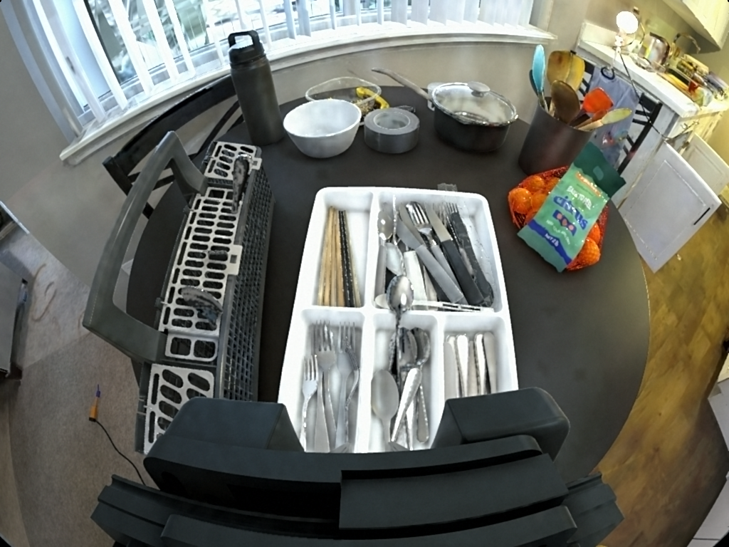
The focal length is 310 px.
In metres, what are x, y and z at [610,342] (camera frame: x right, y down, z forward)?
(0.406, 0.113, 0.396)

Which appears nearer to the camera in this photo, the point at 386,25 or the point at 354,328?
the point at 354,328

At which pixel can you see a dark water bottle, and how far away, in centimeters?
(256, 86), 53.7 centimeters

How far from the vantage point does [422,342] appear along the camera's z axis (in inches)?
15.97

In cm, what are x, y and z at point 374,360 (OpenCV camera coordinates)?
(1.4, 11.4, 40.3)

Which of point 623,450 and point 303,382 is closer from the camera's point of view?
point 303,382

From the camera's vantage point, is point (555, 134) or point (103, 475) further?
point (103, 475)

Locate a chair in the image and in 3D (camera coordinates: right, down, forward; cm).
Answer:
(211, 97), at (-40.7, -46.5, 67.1)

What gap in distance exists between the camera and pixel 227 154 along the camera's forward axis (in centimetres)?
66.4

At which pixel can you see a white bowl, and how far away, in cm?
[322, 132], 67.4 cm

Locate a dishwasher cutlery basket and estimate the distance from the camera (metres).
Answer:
[187,370], 0.262 metres

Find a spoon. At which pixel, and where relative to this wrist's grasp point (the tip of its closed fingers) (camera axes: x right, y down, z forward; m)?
[402, 302], offset (0.045, -0.053, 0.246)

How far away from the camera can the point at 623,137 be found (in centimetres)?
89.4

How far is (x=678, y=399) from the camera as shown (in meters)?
0.902

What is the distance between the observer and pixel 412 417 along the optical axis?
1.171 feet

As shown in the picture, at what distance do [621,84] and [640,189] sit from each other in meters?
0.612

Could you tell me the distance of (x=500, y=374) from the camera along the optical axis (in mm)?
370

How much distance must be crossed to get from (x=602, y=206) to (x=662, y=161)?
1.218m

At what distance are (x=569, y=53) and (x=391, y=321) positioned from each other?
0.663 m

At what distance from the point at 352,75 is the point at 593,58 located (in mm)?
1293

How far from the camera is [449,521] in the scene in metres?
0.027

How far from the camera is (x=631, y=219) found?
4.113ft
